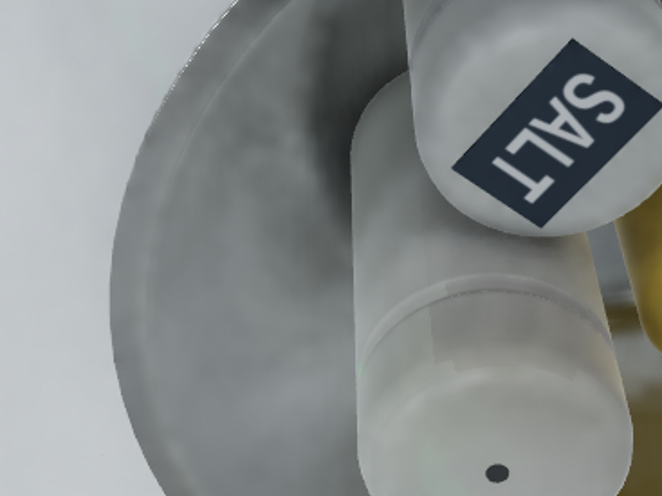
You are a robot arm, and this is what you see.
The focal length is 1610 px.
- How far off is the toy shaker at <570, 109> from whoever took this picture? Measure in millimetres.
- about 215 mm
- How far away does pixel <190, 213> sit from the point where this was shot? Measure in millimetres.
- about 225 mm
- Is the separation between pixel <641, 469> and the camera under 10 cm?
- no
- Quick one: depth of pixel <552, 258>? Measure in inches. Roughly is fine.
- about 9 in
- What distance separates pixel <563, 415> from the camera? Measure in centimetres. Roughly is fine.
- about 21 cm
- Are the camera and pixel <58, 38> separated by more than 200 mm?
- yes
